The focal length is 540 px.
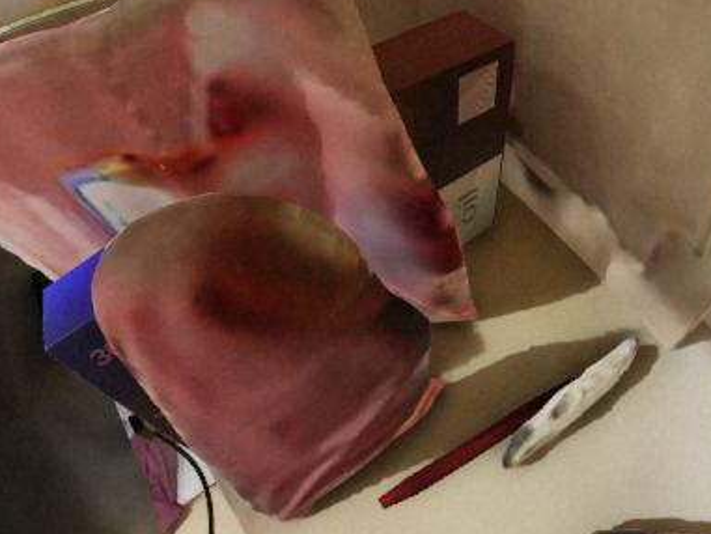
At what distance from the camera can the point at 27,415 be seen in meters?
0.312

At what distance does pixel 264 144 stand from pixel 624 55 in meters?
0.129

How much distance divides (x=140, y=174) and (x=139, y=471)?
415 millimetres

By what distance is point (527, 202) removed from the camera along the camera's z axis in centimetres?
27.9

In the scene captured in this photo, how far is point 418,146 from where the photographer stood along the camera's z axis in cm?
19.5

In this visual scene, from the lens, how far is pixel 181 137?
148mm

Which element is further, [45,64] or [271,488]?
[271,488]

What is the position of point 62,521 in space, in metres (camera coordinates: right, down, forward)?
(-0.204, 0.171, 0.307)

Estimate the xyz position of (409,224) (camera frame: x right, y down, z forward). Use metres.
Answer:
(0.018, -0.014, 0.179)

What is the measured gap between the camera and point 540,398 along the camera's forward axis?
21.9 cm

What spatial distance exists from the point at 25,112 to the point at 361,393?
0.136 meters

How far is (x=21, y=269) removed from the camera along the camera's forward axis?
0.448 meters

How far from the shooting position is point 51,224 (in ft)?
0.612

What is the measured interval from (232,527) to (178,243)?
67.1 cm

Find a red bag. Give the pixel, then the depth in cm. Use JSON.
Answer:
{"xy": [135, 73], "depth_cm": 12.6}

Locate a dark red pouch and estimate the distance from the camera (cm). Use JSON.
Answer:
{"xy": [267, 353], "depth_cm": 12.5}

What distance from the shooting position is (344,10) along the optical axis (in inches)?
4.69

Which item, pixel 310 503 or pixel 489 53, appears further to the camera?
pixel 310 503

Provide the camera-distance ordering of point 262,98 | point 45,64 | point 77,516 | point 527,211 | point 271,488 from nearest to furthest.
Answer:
point 45,64 < point 262,98 < point 271,488 < point 527,211 < point 77,516
